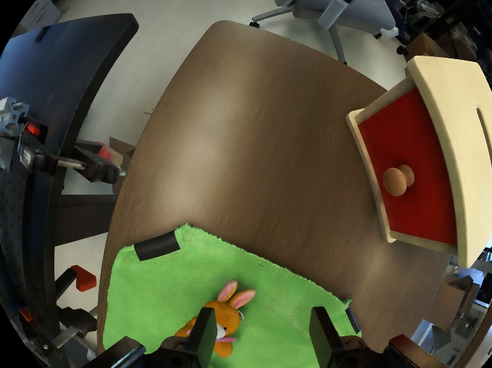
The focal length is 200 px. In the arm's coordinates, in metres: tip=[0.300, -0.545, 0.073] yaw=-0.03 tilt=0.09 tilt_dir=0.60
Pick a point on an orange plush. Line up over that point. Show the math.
Orange plush: pixel (228, 313)
Spot straight below the gripper: (256, 275)
Error right in the image ~ -0.025 m
Error up in the image ~ -0.027 m
Image right, in the arm's axes = (cos(yaw), sin(yaw)) = (cos(-0.03), sin(-0.03)) = (1.000, -0.030)
Image up, in the arm's axes = (-sin(yaw), cos(yaw)) = (0.030, 1.000)
Move = error right * image right + error up * image up = -0.025 * (1.000, -0.030) + (-0.027) * (0.030, 1.000) = (-0.026, -0.026) m
Goal = tip + move = (0.300, -0.545) + (-0.026, -0.026) = (0.274, -0.571) m
Length of the move = sqrt((-0.026)**2 + (-0.026)**2) = 0.037 m
Lined up before moving (within 0.02 m)? 0.037 >= 0.02, so no
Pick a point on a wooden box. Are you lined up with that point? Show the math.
Wooden box: pixel (426, 201)
Spot straight below the gripper: (256, 275)
Error right in the image ~ 0.127 m
Error up in the image ~ 0.067 m
Image right, in the arm's axes = (cos(yaw), sin(yaw)) = (cos(-0.03), sin(-0.03)) = (1.000, -0.030)
Image up, in the arm's axes = (-sin(yaw), cos(yaw)) = (0.030, 1.000)
Move = error right * image right + error up * image up = 0.127 * (1.000, -0.030) + 0.067 * (0.030, 1.000) = (0.129, 0.063) m
Goal = tip + move = (0.300, -0.545) + (0.129, 0.063) = (0.429, -0.482) m
Length of the move = sqrt(0.129**2 + 0.063**2) = 0.144 m
Lined up (within 0.02 m)? 0.144 >= 0.02, so no
